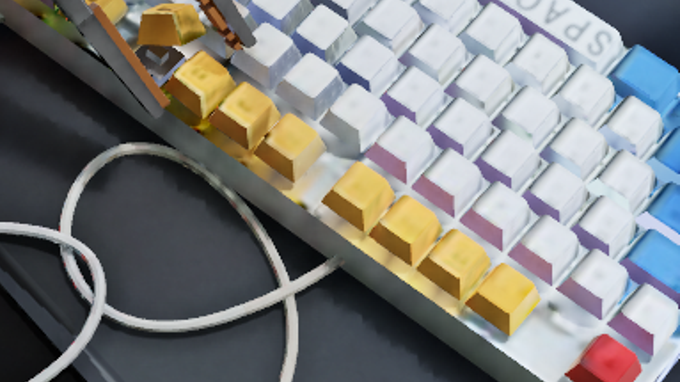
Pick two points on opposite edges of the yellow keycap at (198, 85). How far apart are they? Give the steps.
Real span ≈ 1.7 cm
Opposite edges: (182, 102), (220, 64)
Span in the image = √((220 - 182)² + (102 - 64)²) = 54 px
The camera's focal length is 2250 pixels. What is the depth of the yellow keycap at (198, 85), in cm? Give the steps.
Distance = focal length · real span / span in the image = 2250 · 1.7 / 54 = 70.8 cm
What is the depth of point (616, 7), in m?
0.764
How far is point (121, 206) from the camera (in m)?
0.734
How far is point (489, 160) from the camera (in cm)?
70.4
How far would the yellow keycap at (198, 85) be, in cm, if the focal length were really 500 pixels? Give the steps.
Distance = focal length · real span / span in the image = 500 · 1.7 / 54 = 15.7 cm
